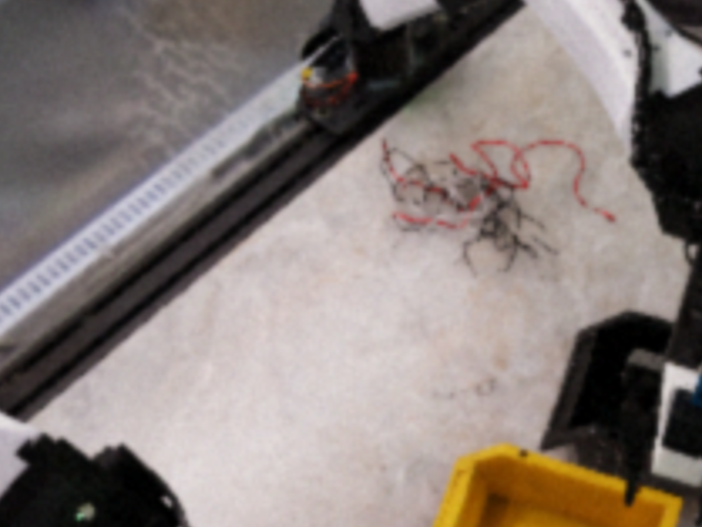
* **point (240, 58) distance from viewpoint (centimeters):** 121.2
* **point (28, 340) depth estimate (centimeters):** 102.6
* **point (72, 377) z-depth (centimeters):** 99.7
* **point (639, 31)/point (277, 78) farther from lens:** point (277, 78)
